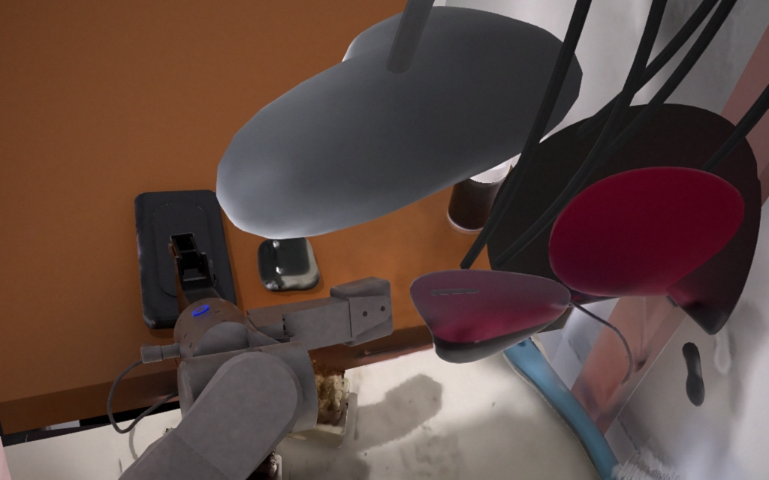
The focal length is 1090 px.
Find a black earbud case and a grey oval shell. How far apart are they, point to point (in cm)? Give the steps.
Black earbud case: at (283, 257), depth ≈ 103.2 cm
Grey oval shell: at (447, 90), depth ≈ 67.3 cm
Offset across the image ≈ 17.4 cm
Depth offset = 103.2 - 67.3 = 35.9 cm
Distance = √(offset across the image² + depth offset²) = √(17.4² + 35.9²) = 39.9 cm
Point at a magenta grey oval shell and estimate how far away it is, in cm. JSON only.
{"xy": [466, 325], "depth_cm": 72.7}
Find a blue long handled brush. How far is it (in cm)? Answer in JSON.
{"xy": [566, 410], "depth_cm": 99.2}
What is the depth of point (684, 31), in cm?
59.9
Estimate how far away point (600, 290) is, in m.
0.771
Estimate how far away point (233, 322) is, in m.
0.761
